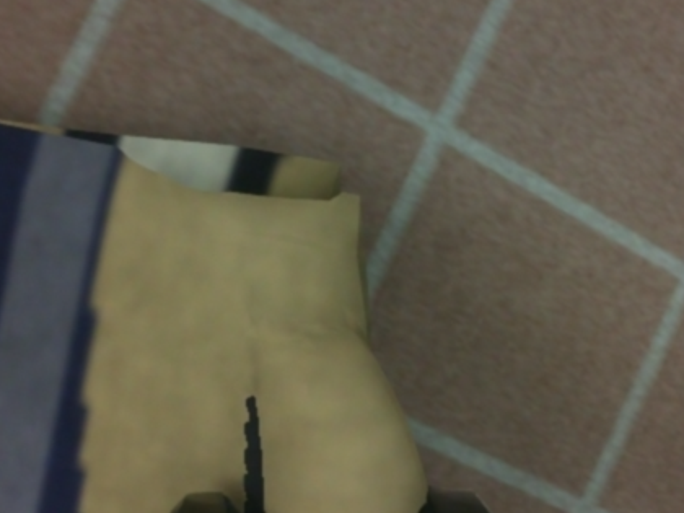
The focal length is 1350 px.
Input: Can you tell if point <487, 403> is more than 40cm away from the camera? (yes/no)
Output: No.
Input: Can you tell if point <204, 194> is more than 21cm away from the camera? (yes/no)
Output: No.
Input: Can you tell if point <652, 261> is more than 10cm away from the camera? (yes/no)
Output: Yes.
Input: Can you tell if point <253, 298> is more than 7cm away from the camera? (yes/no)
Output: Yes.
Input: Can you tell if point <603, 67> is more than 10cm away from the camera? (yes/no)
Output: Yes.
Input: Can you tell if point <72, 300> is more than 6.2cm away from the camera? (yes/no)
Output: Yes.
